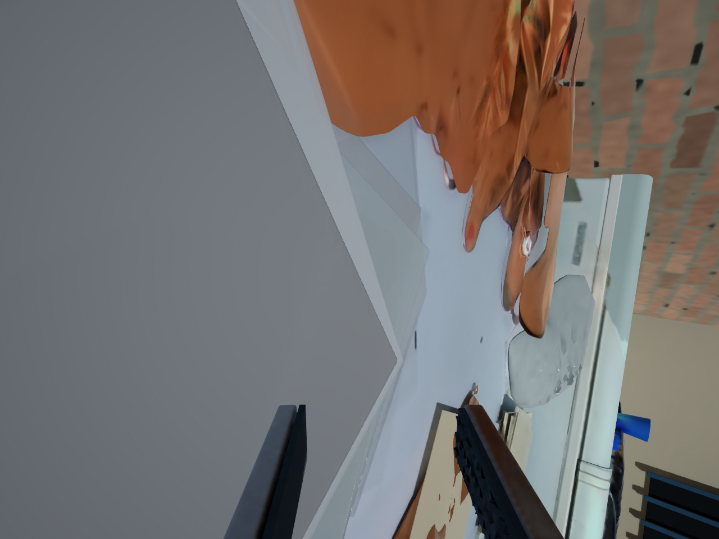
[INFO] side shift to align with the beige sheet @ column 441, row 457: 6.9 centimeters right
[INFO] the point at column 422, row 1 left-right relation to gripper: Right
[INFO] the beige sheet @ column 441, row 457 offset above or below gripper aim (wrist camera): 16.1 centimeters down
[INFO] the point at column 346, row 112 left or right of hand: Left
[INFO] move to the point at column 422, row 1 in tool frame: 3.0 centimeters right; 18.9 centimeters up; 13.8 centimeters forward
